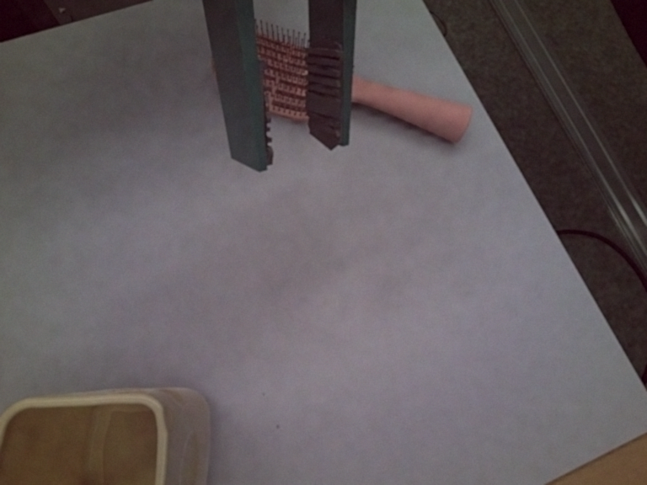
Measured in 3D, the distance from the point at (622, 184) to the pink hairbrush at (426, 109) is 95 centimetres.
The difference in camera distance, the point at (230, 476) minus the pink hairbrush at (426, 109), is -6 centimetres.
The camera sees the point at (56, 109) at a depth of 38 centimetres.
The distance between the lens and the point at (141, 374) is 33 centimetres.
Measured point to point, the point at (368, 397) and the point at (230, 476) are 11 centimetres apart.
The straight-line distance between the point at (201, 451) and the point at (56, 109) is 31 centimetres.
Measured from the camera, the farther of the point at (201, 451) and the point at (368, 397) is the point at (368, 397).
